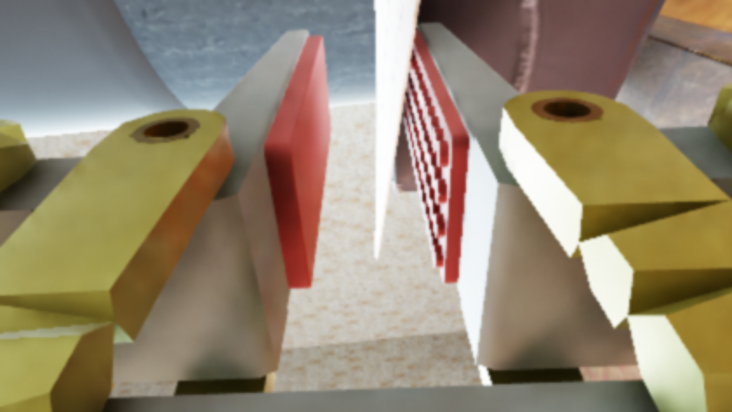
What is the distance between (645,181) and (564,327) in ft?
0.076

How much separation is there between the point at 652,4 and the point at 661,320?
0.365 feet

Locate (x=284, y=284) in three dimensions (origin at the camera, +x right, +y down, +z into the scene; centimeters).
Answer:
(-1.1, 1.0, 6.1)

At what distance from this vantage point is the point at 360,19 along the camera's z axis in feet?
1.414

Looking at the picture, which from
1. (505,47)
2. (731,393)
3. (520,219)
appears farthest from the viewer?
(505,47)

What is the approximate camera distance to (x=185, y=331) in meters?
0.050

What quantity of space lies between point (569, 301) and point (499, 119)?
0.069 ft

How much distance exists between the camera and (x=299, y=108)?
0.063 m

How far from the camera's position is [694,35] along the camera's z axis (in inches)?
5.41

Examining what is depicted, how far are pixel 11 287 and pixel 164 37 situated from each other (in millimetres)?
457

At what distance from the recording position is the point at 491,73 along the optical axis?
69 millimetres

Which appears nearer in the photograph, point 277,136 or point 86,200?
point 86,200

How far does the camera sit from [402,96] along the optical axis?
90 millimetres

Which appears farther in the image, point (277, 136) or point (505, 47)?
point (505, 47)

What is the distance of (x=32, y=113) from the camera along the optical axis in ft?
1.674

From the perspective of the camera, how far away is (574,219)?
31mm

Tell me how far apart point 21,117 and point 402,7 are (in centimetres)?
57.6

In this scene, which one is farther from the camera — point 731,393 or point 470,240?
point 470,240

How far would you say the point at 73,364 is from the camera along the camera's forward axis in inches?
0.83

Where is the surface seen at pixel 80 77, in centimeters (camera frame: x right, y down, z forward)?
(-27.3, -12.2, 45.8)

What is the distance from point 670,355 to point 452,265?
0.041 meters

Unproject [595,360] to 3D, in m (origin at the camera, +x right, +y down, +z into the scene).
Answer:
(0.025, 0.017, 0.052)

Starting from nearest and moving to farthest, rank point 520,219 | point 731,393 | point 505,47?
point 731,393
point 520,219
point 505,47
